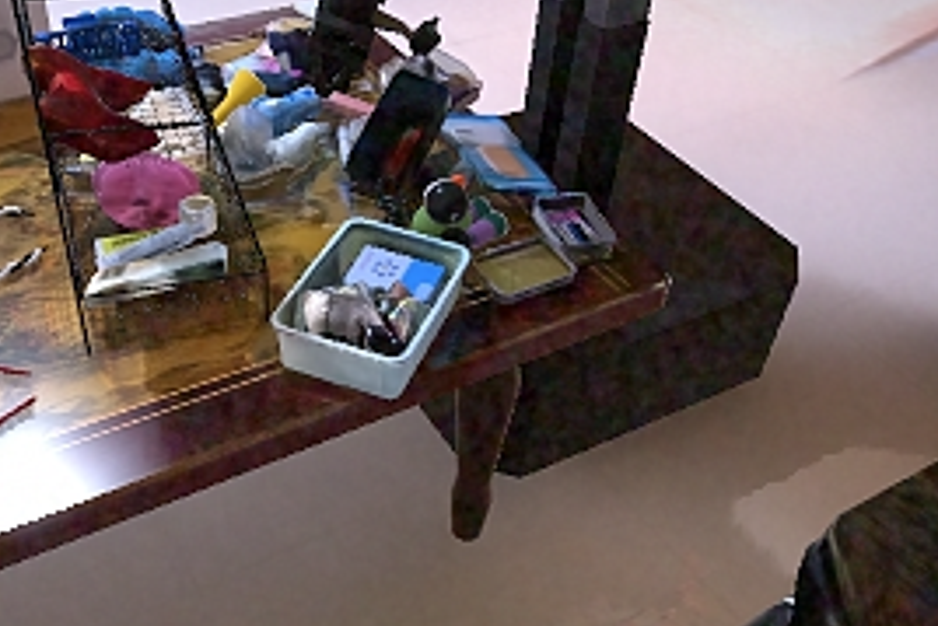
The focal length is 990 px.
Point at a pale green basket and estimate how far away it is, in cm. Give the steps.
Pixel: (411, 243)
Edge pixels: (298, 281), (440, 328)
Apparent size = √((440 - 298)² + (328 - 281)²) = 150 px
True size ≈ 14.5 cm
Distance from the camera = focal length · true size / apparent size = 990 · 14.5 / 150 = 95.7 cm
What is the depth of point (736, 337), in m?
1.519
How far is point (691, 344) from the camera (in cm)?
146.1
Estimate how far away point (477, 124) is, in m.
1.265
